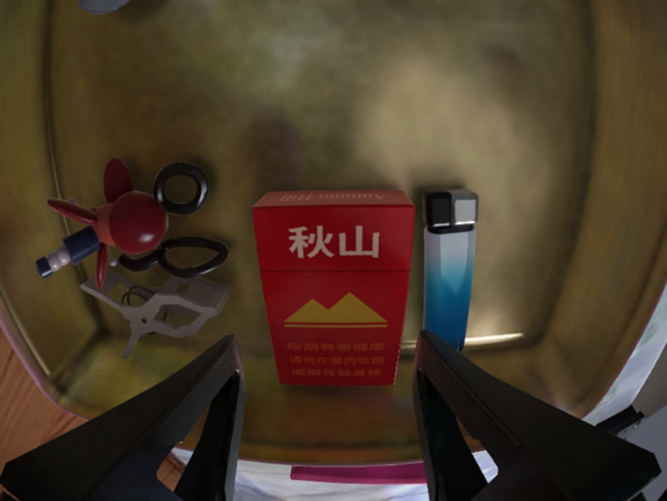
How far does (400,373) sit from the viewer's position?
0.145 metres

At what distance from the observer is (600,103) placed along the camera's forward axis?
0.090 meters

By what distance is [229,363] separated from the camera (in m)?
0.084

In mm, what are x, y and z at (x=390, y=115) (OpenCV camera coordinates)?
(22, -51, 107)

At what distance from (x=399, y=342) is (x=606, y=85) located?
6.00 inches

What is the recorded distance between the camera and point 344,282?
11.0 cm

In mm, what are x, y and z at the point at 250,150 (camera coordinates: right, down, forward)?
(-33, -40, 114)

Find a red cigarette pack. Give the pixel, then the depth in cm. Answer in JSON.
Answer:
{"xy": [359, 301], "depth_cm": 11.3}

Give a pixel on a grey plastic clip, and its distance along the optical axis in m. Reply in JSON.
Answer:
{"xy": [197, 295], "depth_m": 0.128}

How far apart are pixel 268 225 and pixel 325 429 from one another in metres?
0.089

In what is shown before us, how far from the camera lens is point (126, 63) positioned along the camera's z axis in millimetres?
96

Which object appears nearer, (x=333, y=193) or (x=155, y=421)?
(x=155, y=421)

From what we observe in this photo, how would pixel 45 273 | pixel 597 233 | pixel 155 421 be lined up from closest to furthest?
pixel 155 421, pixel 45 273, pixel 597 233

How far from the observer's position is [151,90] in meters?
0.103

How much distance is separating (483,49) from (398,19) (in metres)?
0.036

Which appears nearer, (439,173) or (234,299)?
(439,173)

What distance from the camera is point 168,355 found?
0.502 feet

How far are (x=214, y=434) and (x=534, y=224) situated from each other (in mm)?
154

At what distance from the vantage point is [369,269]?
108 millimetres
